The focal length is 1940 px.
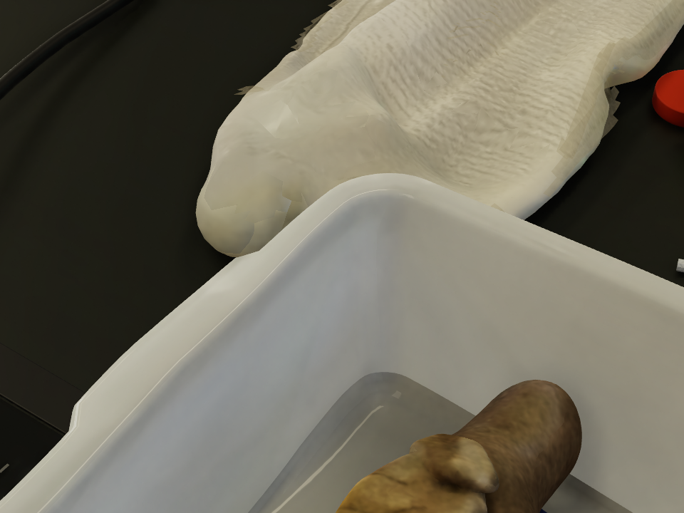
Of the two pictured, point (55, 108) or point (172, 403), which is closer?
point (172, 403)

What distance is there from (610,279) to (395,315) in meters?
0.100

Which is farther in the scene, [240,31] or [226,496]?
[240,31]

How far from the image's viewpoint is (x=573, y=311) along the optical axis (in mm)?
719

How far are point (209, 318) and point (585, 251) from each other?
142 millimetres

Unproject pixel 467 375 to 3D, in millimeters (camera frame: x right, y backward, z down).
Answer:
(49, -766, 47)

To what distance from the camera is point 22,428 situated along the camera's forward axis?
771mm

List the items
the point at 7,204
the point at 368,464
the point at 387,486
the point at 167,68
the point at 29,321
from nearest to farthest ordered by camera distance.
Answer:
the point at 387,486 < the point at 368,464 < the point at 29,321 < the point at 7,204 < the point at 167,68

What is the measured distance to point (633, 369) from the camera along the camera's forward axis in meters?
0.715

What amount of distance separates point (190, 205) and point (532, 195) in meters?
0.153

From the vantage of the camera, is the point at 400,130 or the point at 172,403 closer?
the point at 172,403

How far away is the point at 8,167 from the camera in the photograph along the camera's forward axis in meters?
0.886

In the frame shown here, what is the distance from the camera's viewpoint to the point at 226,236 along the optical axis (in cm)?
82.6

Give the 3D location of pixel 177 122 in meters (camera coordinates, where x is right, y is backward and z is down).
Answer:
(-0.077, -0.915, -0.063)

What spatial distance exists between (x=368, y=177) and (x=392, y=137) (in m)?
0.129

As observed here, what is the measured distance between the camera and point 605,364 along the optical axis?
0.721 metres

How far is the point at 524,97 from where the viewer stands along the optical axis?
0.903 m

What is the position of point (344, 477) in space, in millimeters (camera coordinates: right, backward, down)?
(1, -758, 86)

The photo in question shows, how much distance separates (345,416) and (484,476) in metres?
0.136

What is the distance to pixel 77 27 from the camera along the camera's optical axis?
3.074 ft

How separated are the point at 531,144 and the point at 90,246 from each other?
0.204m

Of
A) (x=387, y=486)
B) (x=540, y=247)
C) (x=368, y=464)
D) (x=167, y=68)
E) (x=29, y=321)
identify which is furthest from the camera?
(x=167, y=68)

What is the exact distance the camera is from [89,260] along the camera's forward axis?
0.844 m
